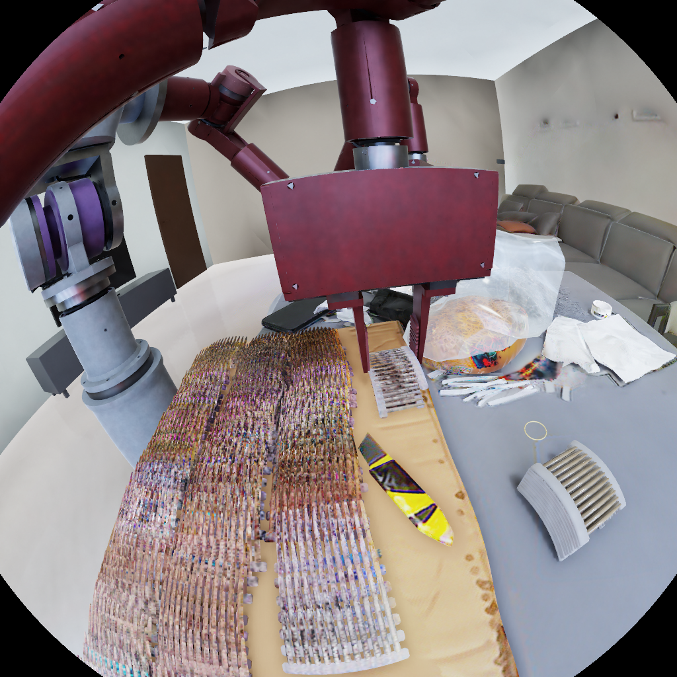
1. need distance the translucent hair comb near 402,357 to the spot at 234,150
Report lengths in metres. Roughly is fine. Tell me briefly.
The distance from the translucent hair comb near 402,357 to the spot at 234,150 is 0.57 metres.
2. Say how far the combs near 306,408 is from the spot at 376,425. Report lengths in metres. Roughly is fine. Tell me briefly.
Going straight from the combs near 306,408 to the spot at 376,425 covers 0.06 metres.
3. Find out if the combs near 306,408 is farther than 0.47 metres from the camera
No
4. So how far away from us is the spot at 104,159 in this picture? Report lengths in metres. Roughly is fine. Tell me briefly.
The estimated depth of the spot at 104,159 from the camera is 0.23 metres.
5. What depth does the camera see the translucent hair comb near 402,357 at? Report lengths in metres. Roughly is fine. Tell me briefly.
The translucent hair comb near 402,357 sits 0.26 metres from the camera.
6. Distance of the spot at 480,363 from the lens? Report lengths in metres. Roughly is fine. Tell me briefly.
From the lens, the spot at 480,363 is about 0.26 metres away.
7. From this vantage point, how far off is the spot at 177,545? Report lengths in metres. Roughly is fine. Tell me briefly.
Along the camera's viewing axis, the spot at 177,545 is 0.14 metres out.
